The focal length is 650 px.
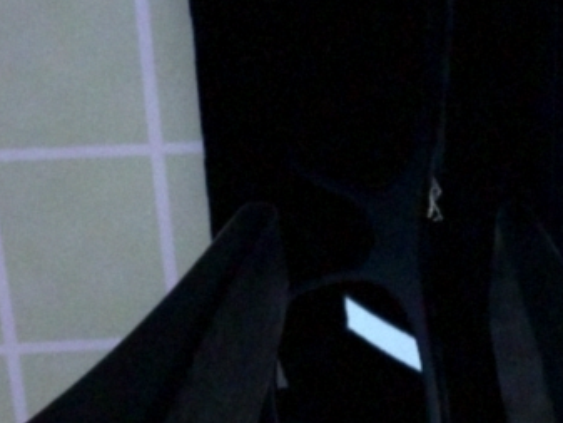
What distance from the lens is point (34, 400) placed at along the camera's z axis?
182 millimetres

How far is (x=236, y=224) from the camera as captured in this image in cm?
10.8

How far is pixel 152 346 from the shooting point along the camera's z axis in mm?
86

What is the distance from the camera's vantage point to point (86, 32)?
0.155 m

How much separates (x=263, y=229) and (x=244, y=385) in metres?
0.023

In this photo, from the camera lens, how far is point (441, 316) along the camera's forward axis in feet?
0.502

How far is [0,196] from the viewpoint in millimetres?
169

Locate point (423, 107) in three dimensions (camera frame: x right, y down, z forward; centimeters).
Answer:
(2.6, -1.9, 11.7)

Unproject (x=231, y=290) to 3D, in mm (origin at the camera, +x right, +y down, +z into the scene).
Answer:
(-6, 11, 97)

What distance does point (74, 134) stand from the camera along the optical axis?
0.161m

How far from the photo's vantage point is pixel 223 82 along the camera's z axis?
0.418 feet

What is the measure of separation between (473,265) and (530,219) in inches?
2.21
